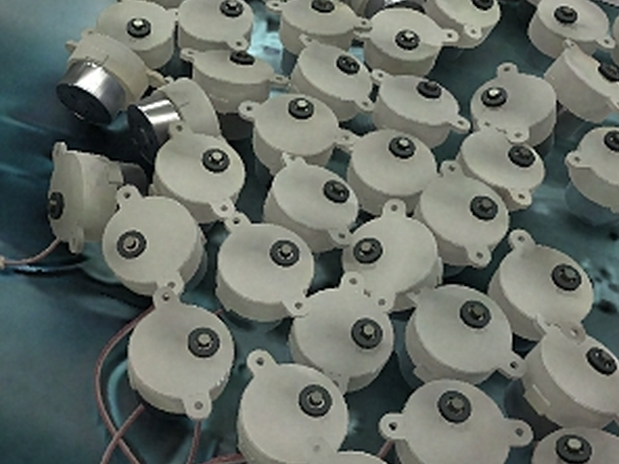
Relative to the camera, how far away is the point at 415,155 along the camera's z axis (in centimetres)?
27.9

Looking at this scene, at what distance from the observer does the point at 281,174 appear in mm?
260

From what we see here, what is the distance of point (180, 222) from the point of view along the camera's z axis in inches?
9.45

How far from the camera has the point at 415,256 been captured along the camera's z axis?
246mm

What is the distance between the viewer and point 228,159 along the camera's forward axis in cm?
26.0

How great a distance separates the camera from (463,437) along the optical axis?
0.713 ft

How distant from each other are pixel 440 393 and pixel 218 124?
0.404 feet

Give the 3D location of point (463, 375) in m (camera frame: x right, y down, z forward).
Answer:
(0.046, 0.043, 0.231)

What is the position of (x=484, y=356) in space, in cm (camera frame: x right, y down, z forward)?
(5.3, 3.8, 23.4)

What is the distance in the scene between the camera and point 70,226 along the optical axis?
24.7 centimetres

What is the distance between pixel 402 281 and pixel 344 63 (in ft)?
0.324

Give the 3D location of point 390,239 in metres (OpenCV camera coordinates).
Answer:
(0.026, 0.003, 0.252)

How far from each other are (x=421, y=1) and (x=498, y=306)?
15.2cm

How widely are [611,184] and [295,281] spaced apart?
0.125 m

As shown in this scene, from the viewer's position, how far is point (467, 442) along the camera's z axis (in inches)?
8.53

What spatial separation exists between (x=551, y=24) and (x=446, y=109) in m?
0.078

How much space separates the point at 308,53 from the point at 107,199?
0.101 metres

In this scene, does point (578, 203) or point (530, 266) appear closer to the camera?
point (530, 266)

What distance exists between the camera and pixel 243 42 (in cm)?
29.9
